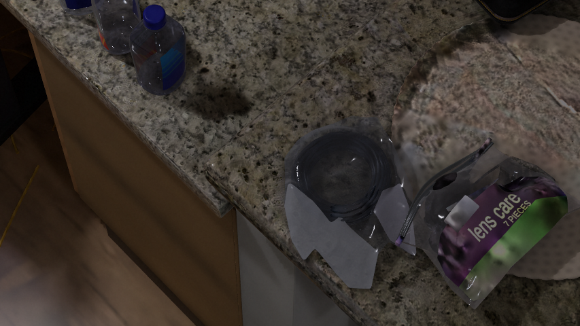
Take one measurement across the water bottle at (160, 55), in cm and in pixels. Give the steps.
Physical size ≈ 7.4 cm
Edges: (133, 60), (186, 51)
Size in pixels = sqrt((186 - 133)^2 + (60 - 51)^2) = 54 px
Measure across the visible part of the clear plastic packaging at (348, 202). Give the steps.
Physical size ≈ 22.9 cm
Edges: (348, 116), (348, 287)
Size in pixels = 287 - 116 = 171 px
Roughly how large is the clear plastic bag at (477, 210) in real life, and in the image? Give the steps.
Physical size ≈ 15.2 cm
Edges: (440, 171), (522, 257)
Size in pixels = sqrt((522 - 440)^2 + (257 - 171)^2) = 119 px
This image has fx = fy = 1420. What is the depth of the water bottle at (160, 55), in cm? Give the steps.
Depth = focal length * physical size / size in pixels = 1420 * 7.4 / 54 = 194.6 cm
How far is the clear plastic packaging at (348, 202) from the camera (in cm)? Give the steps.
Depth = focal length * physical size / size in pixels = 1420 * 22.9 / 171 = 190.2 cm
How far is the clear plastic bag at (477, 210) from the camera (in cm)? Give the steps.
Depth = focal length * physical size / size in pixels = 1420 * 15.2 / 119 = 181.4 cm
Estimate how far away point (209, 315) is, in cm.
253.4
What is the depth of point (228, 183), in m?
1.835
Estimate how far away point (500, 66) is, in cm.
193.6
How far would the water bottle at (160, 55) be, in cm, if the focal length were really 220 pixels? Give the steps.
Depth = focal length * physical size / size in pixels = 220 * 7.4 / 54 = 30.1 cm
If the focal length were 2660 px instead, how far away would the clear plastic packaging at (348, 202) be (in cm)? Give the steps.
Depth = focal length * physical size / size in pixels = 2660 * 22.9 / 171 = 356.2 cm
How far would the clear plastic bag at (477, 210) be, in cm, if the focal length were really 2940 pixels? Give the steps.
Depth = focal length * physical size / size in pixels = 2940 * 15.2 / 119 = 375.5 cm
